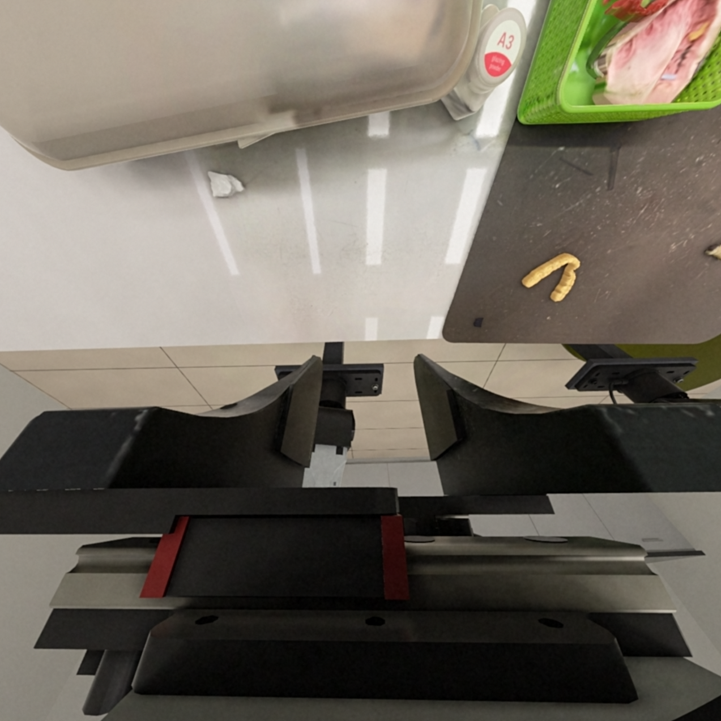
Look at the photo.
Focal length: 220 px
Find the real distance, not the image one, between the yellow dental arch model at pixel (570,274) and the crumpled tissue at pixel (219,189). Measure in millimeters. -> roughly 437 mm
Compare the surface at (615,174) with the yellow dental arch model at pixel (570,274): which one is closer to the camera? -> the surface at (615,174)
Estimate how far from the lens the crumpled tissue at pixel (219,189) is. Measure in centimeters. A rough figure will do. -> roughly 23 cm
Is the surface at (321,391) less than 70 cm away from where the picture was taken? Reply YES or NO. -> YES
